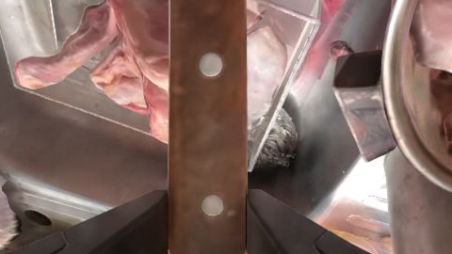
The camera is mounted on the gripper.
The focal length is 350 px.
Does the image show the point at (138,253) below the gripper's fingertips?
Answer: Yes
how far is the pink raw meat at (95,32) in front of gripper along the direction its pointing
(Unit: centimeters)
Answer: About 28.9 cm
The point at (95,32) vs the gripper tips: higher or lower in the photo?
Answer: Higher
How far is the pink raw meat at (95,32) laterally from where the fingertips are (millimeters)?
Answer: Left 131 mm
